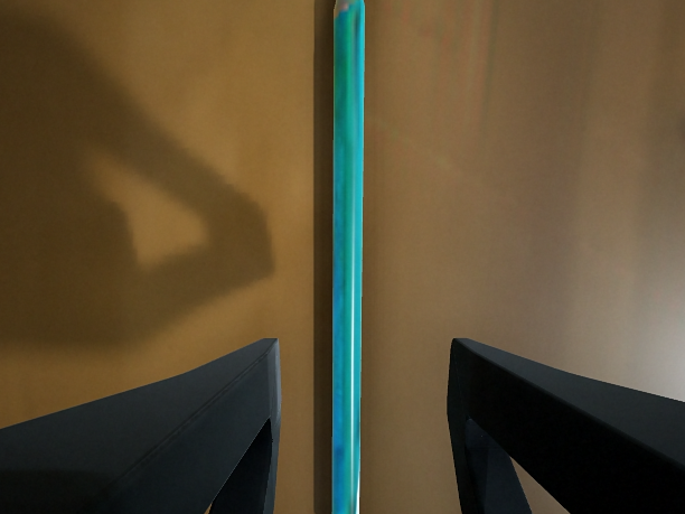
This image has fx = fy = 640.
Question: Identify whichever of the teal writing utensil at pixel <346, 276> and the point at <480, 491> lies farther from the camera.
Answer: The teal writing utensil at pixel <346, 276> lies farther out.

Question: Which is closer to the camera if you compare the point at <497, 503> and the point at <91, 480>?
Answer: That's the point at <91, 480>.

Question: Let me know the depth of the point at <503, 487>.
Answer: The camera is 8.8 centimetres from the point at <503, 487>.

Question: Measure the point at <629, 421> to the teal writing utensil at pixel <346, 276>, straight line.
Answer: Just about 9.3 centimetres.

Question: What is the distance between the camera and the point at <651, 449>?
Answer: 4.3 centimetres or so.

Question: the depth at the point at <629, 421>?
Answer: Around 5.0 centimetres.

Question: How far away from the viewer does the point at <238, 408> sit?
Answer: Roughly 6.9 centimetres from the viewpoint.

Question: Find the real distance, not the image one, between the point at <238, 408> and the point at <91, 480>.
Answer: Approximately 3.3 centimetres.

